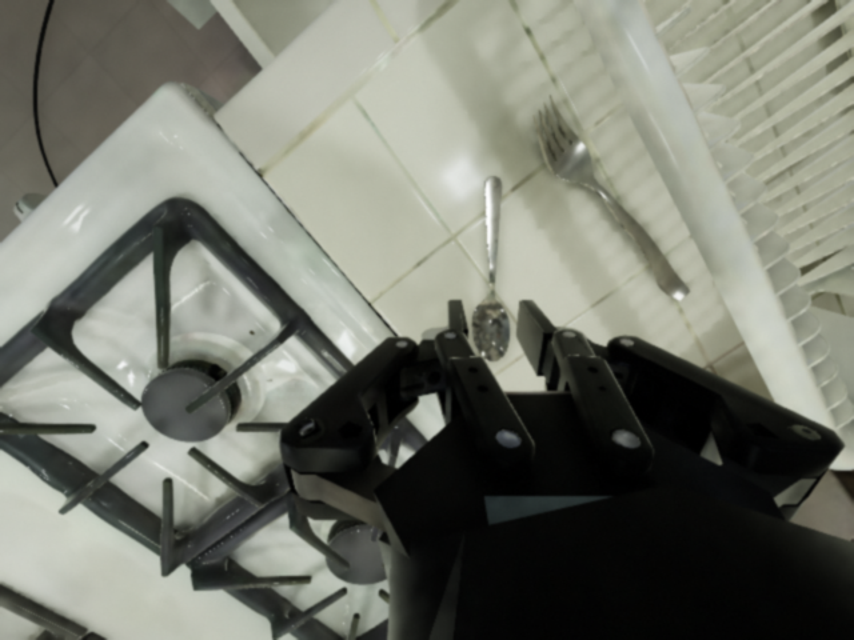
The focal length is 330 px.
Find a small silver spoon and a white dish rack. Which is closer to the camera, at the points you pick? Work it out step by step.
Small silver spoon: pixel (497, 338), depth ~ 25.8 cm
White dish rack: pixel (799, 340), depth ~ 15.6 cm
Compare the depths: 15.6 < 25.8
Closer to the camera: white dish rack
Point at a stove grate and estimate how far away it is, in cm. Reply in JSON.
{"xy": [170, 226], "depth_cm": 21.0}
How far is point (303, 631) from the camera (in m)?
0.363
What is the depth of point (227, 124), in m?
0.211
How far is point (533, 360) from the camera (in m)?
0.145
